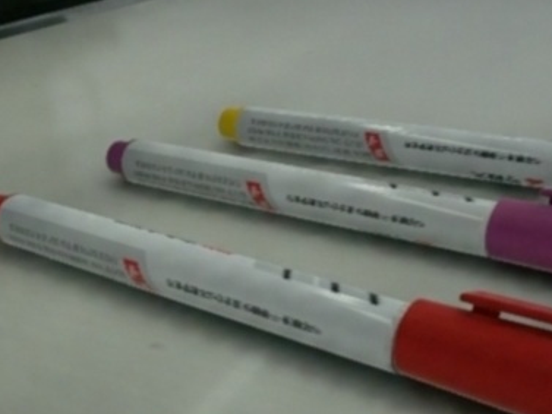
Operator: What is the distance between the camera and the spot at pixel (x=227, y=128)? In centimetres, please.
Robot: approximately 21.3 centimeters
Operator: What is the distance between the camera and the spot at pixel (x=73, y=82)? In centimetres, please.
Robot: approximately 31.5 centimeters
Operator: What is the distance between the camera and the spot at pixel (x=259, y=211)? In centimetres, please.
Robot: approximately 17.0 centimeters
Operator: What is the distance between the camera and the spot at pixel (x=28, y=389)? In centimetres, please.
Robot: approximately 11.1 centimeters
Operator: What is the distance between the camera and the spot at pixel (x=529, y=269)? In centimetres, please.
Robot: approximately 13.8 centimeters
